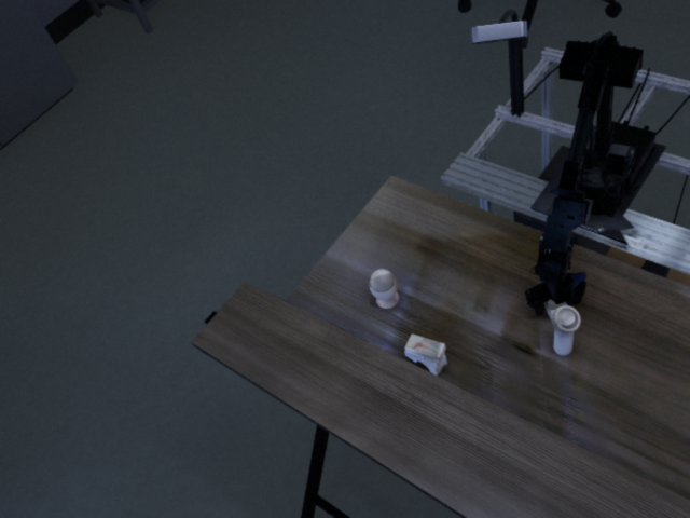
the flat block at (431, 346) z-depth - 1.140 m.
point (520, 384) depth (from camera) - 1.133 m.
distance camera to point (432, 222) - 1.376 m.
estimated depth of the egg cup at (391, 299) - 1.274 m.
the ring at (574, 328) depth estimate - 1.074 m.
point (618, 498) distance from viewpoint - 0.874 m.
